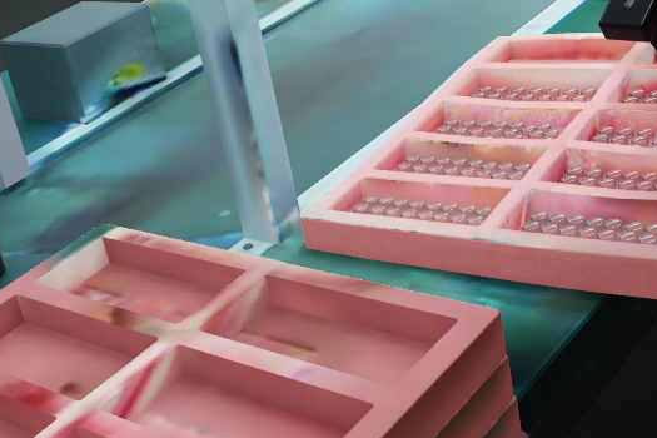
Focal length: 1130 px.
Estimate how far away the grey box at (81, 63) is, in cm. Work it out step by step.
Physical size ≈ 18.5 cm
Endpoints: (12, 86), (157, 39)
Apparent size = √((157 − 12)² + (86 − 39)²) = 152 px
Depth = focal length × physical size / apparent size = 1130 × 18.5 / 152 = 137.5 cm
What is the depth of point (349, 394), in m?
0.550
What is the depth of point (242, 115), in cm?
89.8
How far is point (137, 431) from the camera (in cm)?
56.2
